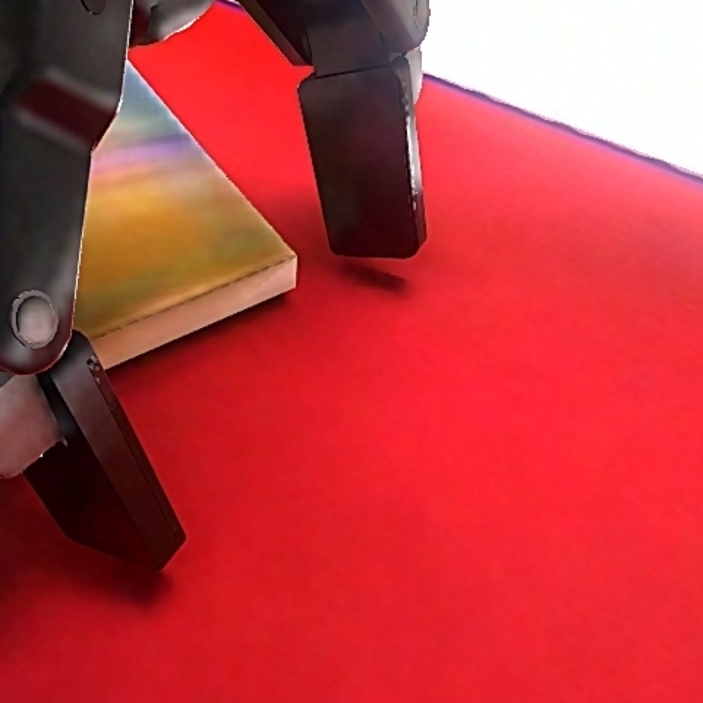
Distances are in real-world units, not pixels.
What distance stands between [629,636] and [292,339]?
8.4cm

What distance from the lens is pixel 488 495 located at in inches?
4.89

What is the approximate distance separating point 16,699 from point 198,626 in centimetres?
2.8

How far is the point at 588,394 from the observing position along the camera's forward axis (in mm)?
146

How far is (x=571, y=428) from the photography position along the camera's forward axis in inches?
5.46

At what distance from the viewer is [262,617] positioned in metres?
0.101

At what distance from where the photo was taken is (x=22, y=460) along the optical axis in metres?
0.074

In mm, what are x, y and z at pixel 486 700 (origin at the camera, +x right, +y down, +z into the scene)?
(19, 50, 96)

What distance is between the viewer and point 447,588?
0.109 meters

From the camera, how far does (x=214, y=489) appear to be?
11.9 cm

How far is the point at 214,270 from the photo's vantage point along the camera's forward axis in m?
0.146

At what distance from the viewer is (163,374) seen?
0.140 meters

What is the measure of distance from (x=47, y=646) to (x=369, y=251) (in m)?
0.108

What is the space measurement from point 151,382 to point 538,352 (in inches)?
3.18

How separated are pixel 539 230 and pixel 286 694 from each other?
13.6 cm

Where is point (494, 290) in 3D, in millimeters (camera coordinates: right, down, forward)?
(31, -12, 170)

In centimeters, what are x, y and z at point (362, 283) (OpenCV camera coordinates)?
(0.1, -1.4, 16.8)
